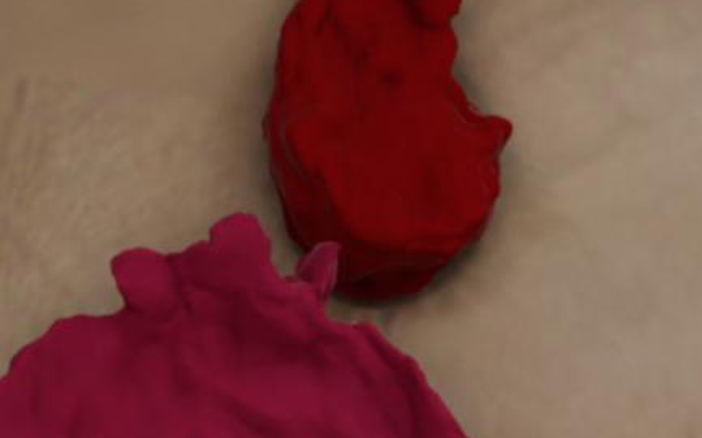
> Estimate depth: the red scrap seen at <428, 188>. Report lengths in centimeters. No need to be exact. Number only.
50
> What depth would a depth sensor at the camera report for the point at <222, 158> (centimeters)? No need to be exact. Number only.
51
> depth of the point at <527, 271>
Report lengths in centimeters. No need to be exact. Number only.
51
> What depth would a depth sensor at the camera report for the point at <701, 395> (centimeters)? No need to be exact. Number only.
50
